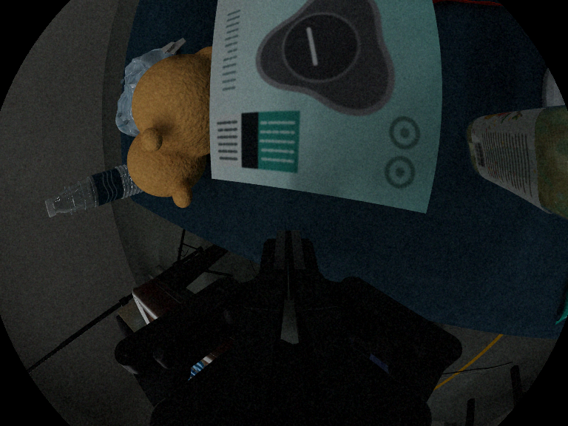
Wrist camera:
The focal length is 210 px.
Taken left-right from the claw, the clear water bottle at [112, 190] is located 12.7 inches to the left.
When the yellow plush toy at [185, 114] and point [515, 238] are compared by distance to the fingertips, the closer is the yellow plush toy at [185, 114].
For the fingers to line up with point [453, 284], the hand should shift 8.3 inches to the right.
Measured sideways from the fingers, the position of point [362, 248] is 3.5 inches to the right.
To bring the jaws onto point [453, 284] vertically in the wrist view, the gripper should travel 3.6 inches down.
